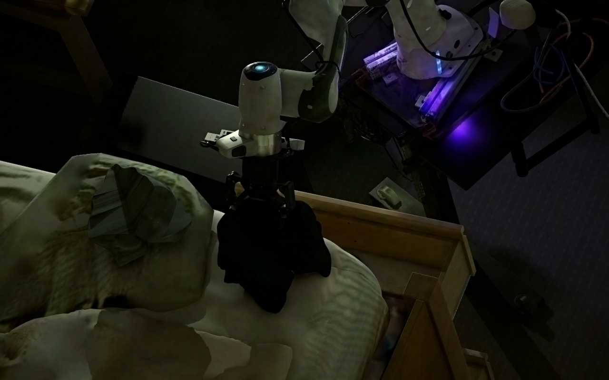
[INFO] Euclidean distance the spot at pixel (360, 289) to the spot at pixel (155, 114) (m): 1.4
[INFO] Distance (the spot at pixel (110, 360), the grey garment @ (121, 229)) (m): 0.3
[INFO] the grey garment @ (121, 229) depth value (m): 4.4
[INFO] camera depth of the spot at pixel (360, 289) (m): 4.4
